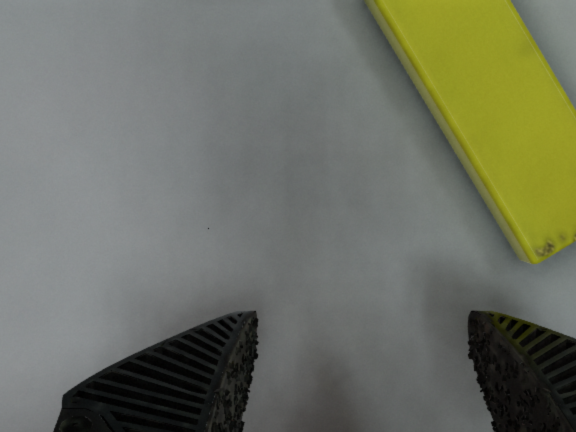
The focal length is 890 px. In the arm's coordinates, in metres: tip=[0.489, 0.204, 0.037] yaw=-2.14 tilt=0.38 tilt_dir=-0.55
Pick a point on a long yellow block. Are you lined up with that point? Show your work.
Long yellow block: at (535, 187)
Where the gripper would land: (346, 297)
Error right in the image ≈ 0.048 m
Error up in the image ≈ 0.031 m
Image right, in the arm's axes = (cos(yaw), sin(yaw)) = (cos(-2.14), sin(-2.14)) = (-0.539, -0.842)
Image up, in the arm's axes = (-sin(yaw), cos(yaw)) = (0.842, -0.539)
Move = error right · image right + error up · image up = 0.048 · (-0.539, -0.842) + 0.031 · (0.842, -0.539) = (0.000, -0.057) m
Target = tip + move = (0.489, 0.204) + (0.000, -0.057) = (0.489, 0.147) m
Length of the move = √(0.000² + (-0.057)²) = 0.057 m
Lined up (within 0.02 m)? 0.057 ≥ 0.02, so no
